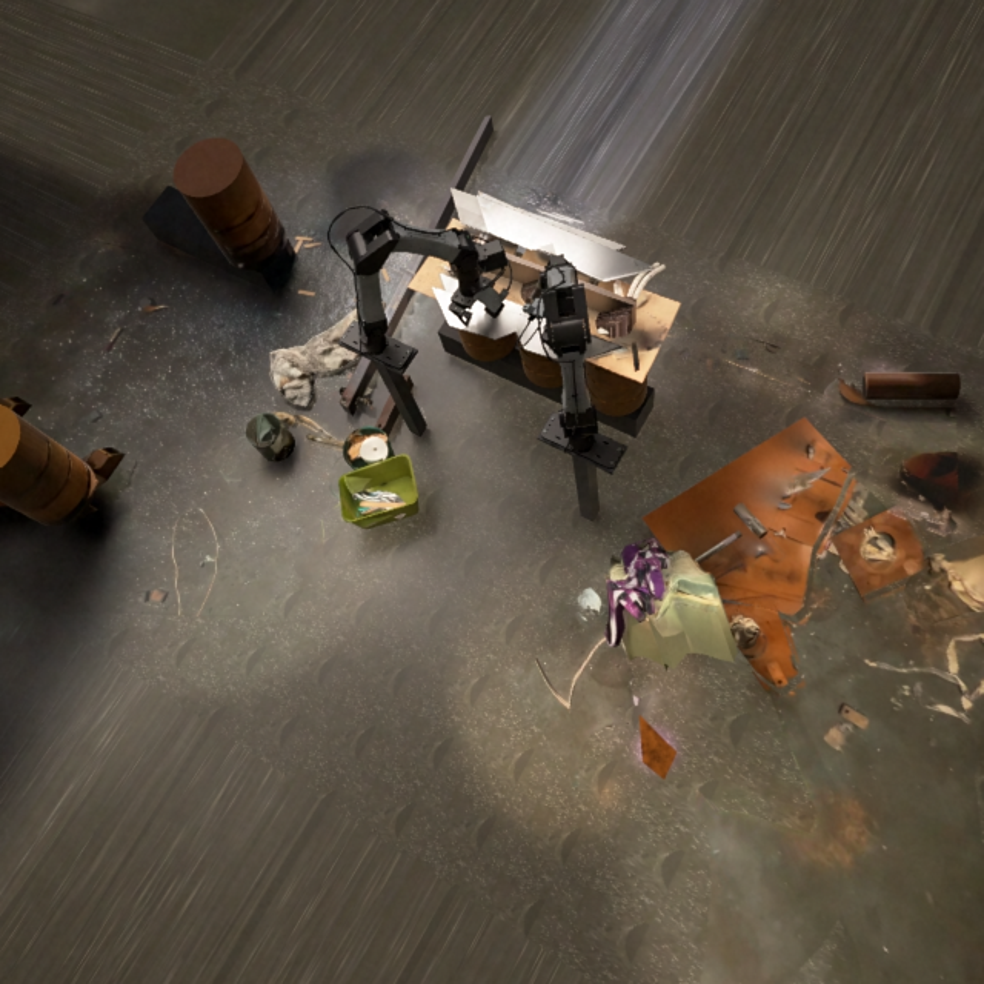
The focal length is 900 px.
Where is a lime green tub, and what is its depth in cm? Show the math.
Position in the image: (362, 482)
Edge pixels: (341, 506), (414, 482)
Size in the image = √((414 − 341)² + (506 − 482)²) = 77 px
Physical size ≈ 24.7 cm
Distance = focal length × physical size / size in the image = 900 × 24.7 / 77 = 288.7 cm
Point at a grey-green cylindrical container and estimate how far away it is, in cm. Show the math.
Position in the image: (283, 443)
Edge pixels: (252, 418), (288, 454)
Size in the image = √((288 − 252)² + (454 − 418)²) = 51 px
Physical size ≈ 16.0 cm
Distance = focal length × physical size / size in the image = 900 × 16.0 / 51 = 282.4 cm
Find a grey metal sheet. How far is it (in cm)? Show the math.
Position in the image: (498, 214)
Edge pixels: (483, 213), (627, 272)
Size in the image = √((627 − 483)² + (272 − 213)²) = 156 px
Physical size ≈ 43.9 cm
Distance = focal length × physical size / size in the image = 900 × 43.9 / 156 = 253.3 cm
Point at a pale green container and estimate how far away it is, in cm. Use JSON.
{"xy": [683, 628], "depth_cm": 224.1}
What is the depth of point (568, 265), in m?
2.072
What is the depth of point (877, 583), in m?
2.475
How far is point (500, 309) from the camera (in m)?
2.286
